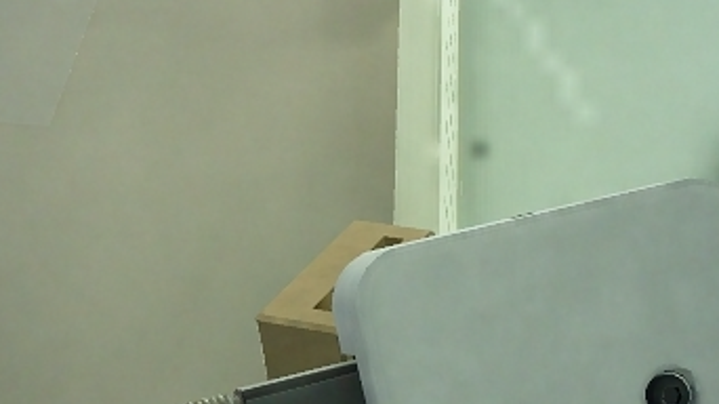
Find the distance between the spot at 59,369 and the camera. I'd say 54.7 cm.
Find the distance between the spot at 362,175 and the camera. I'd say 57.7 cm.
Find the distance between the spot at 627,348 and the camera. I'd say 24.6 cm.
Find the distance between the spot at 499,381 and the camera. I'd say 24.3 cm.
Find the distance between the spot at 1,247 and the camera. I'd say 56.6 cm.
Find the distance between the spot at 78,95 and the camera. I'd say 59.0 cm.
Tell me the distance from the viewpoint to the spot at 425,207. About 44.8 cm from the camera.
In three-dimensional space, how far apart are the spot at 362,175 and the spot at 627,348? About 33.4 cm.
